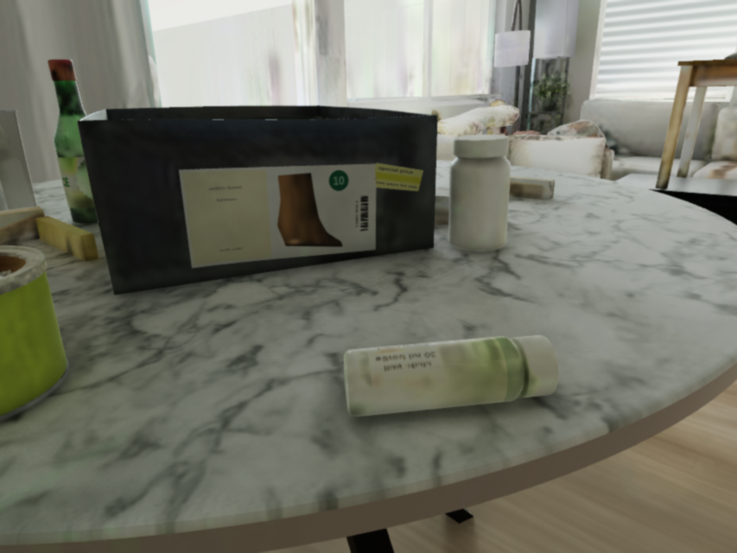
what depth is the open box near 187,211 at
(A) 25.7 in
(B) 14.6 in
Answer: B
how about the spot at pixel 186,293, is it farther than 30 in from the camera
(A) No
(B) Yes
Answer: A
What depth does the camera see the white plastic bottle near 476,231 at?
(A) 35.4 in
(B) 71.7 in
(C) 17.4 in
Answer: C
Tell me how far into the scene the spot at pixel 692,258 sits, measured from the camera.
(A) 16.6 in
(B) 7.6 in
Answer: A
